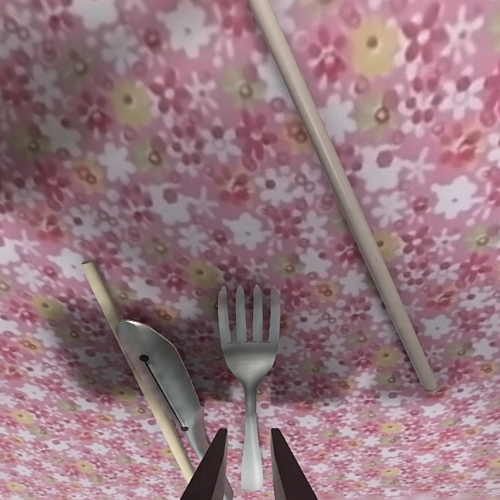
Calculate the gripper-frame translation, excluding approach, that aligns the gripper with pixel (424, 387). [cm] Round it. Right 9cm; up 2cm
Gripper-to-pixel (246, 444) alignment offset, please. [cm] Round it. Left 0cm; down 2cm
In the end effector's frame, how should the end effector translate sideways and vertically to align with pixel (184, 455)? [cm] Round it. Left 4cm; down 4cm
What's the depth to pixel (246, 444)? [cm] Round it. 13cm
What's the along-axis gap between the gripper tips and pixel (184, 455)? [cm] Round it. 3cm
